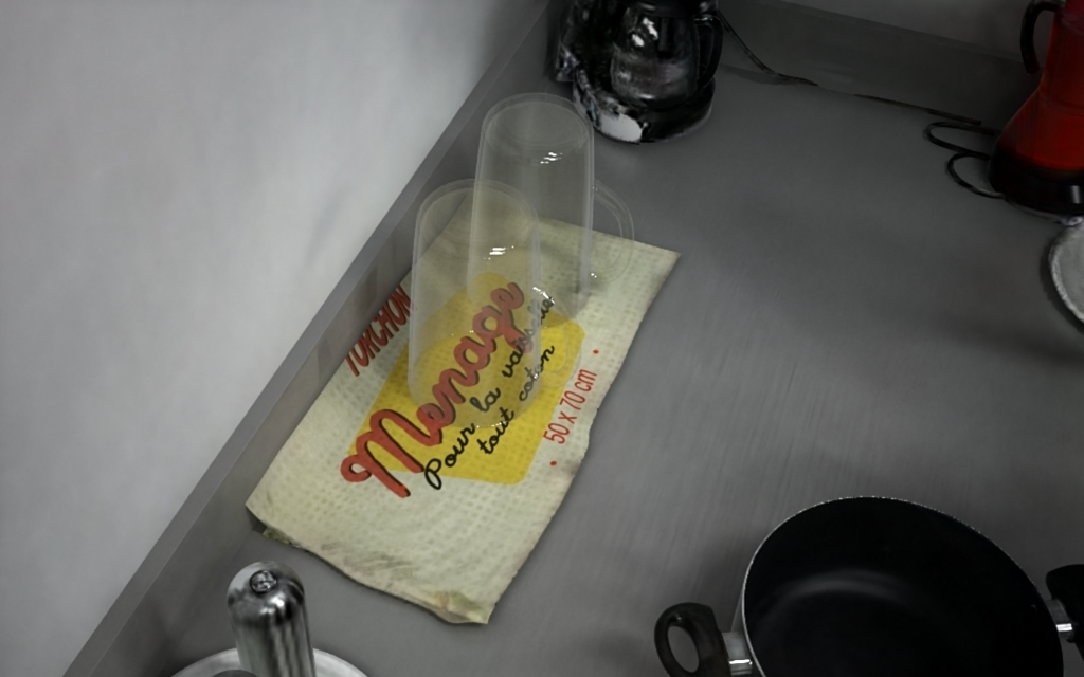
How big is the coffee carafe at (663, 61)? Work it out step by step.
Real size ≈ 12.9 cm
Opposite edges: (610, 58), (718, 65)
Apparent size = √((718 - 610)² + (65 - 58)²) = 108 px
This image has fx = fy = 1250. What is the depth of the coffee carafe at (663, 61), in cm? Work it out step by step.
Distance = focal length · real size / apparent size = 1250 · 12.9 / 108 = 149.3 cm
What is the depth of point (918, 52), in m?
1.557
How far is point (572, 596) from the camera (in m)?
1.077
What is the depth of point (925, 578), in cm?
108.0
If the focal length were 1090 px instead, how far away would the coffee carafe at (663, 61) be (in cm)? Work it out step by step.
Distance = focal length · real size / apparent size = 1090 · 12.9 / 108 = 130.2 cm
